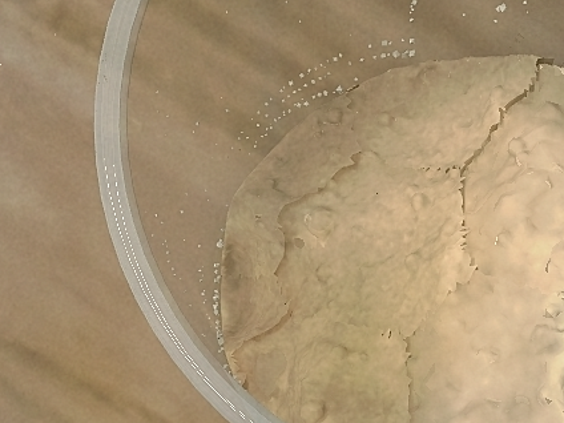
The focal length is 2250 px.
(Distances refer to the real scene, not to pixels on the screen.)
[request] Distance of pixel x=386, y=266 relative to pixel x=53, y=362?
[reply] 68 mm
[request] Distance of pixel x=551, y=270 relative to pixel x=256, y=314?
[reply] 52 mm
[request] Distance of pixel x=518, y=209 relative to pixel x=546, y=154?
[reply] 9 mm
